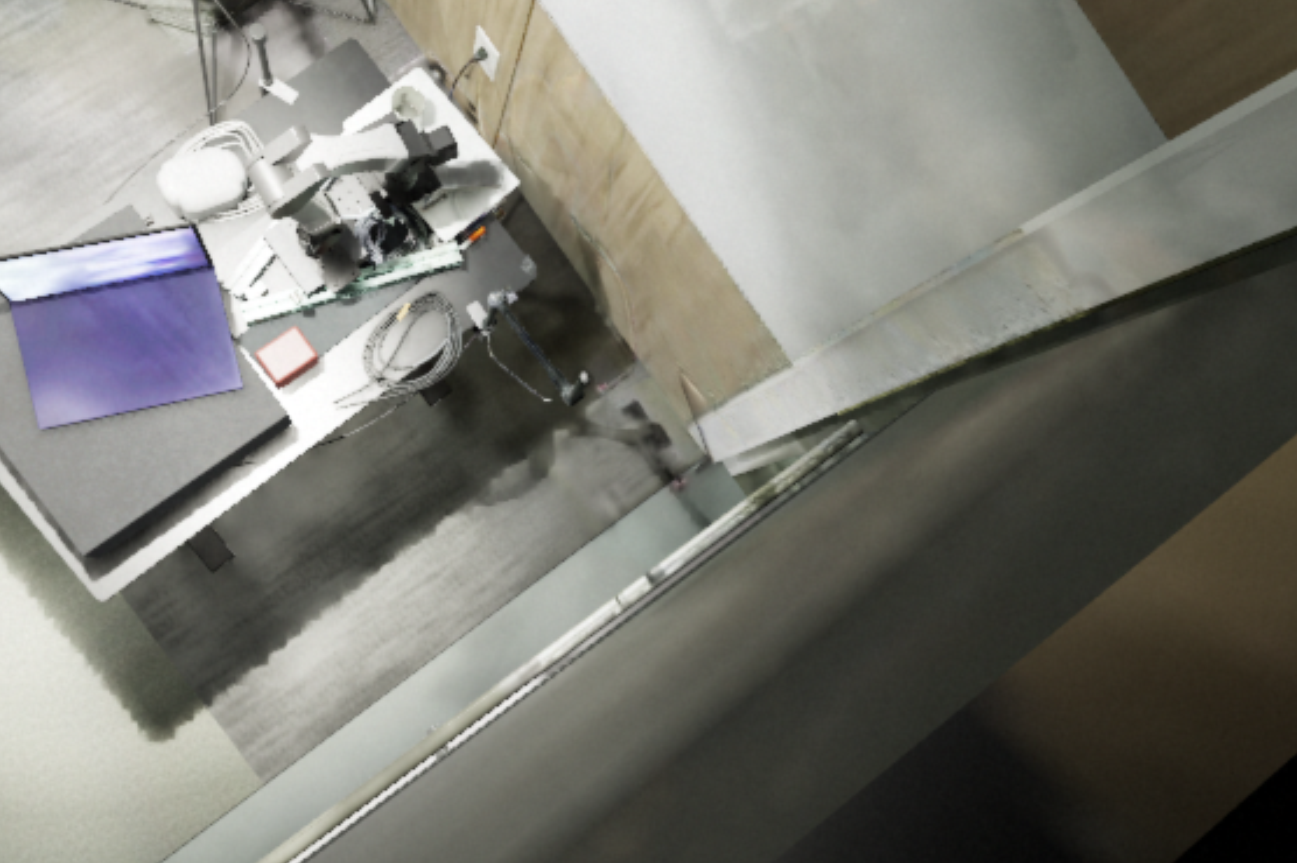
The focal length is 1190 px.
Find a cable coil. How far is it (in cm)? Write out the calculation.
Position in the image: (369, 351)
Edge pixels: (375, 324), (411, 391)
Span in the image = √((411 − 375)² + (391 − 324)²) = 76 px
Physical span ≈ 14.9 cm
Distance = focal length × physical span ÷ span in the image = 1190 × 14.9 ÷ 76 = 233.3 cm
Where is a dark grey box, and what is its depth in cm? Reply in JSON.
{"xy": [99, 479], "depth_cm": 211.6}
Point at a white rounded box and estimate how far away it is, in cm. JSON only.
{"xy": [199, 176], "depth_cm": 219.5}
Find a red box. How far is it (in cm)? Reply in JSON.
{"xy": [288, 365], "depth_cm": 223.0}
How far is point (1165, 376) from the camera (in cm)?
116.5
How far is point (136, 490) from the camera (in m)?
2.13
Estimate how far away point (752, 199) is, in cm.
219.6
